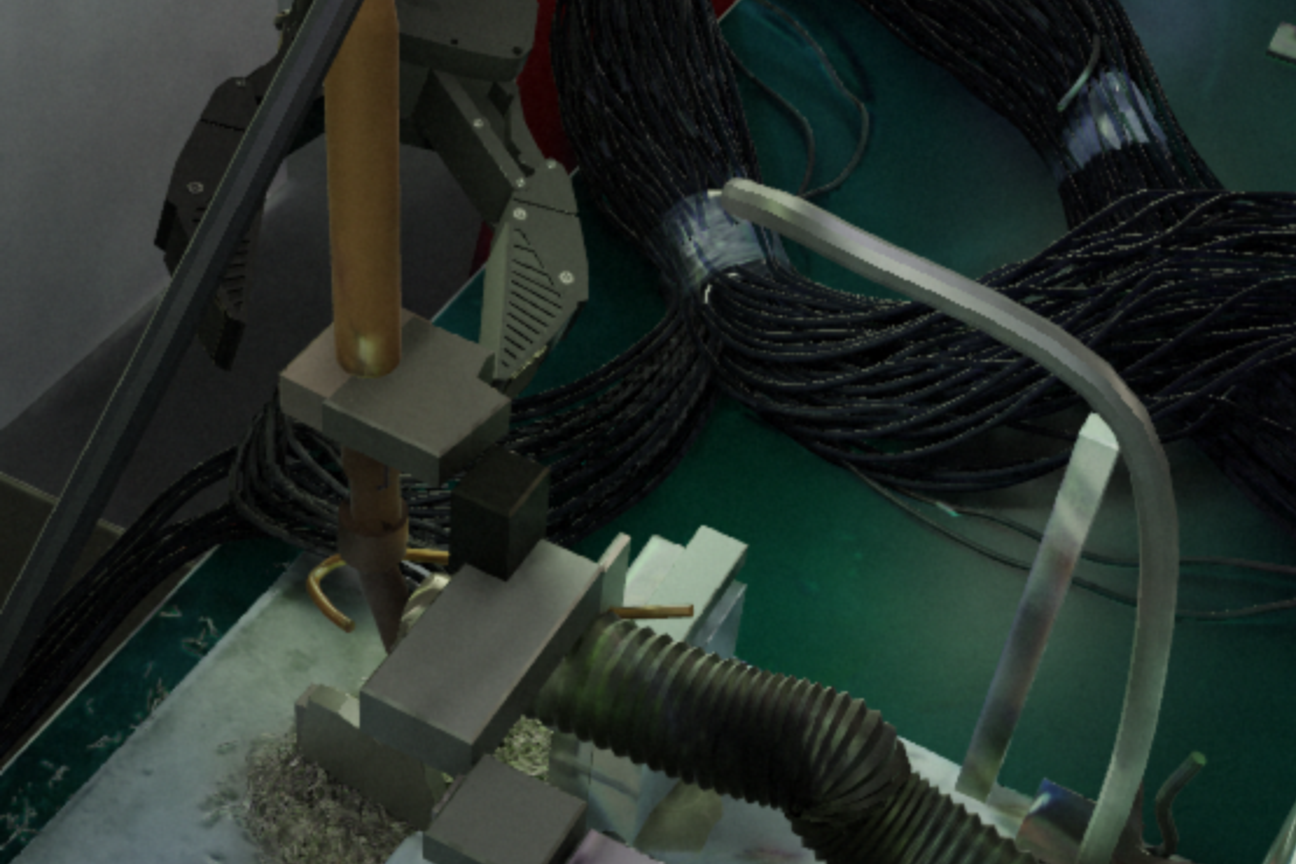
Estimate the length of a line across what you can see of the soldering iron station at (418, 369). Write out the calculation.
True size ≈ 5.8 cm
Opposite edges: (280, 404), (494, 351)
Size in pixels = √((494 − 280)² + (404 − 351)²) = 220 px
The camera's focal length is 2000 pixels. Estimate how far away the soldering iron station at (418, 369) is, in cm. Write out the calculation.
Depth = focal length × true size ÷ size in pixels = 2000 × 5.8 ÷ 220 = 52.7 cm
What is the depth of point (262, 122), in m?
0.32
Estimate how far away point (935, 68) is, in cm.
104.8
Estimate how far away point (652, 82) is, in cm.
91.3
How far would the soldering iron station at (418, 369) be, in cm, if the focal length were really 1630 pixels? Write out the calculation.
Depth = focal length × true size ÷ size in pixels = 1630 × 5.8 ÷ 220 = 43.0 cm
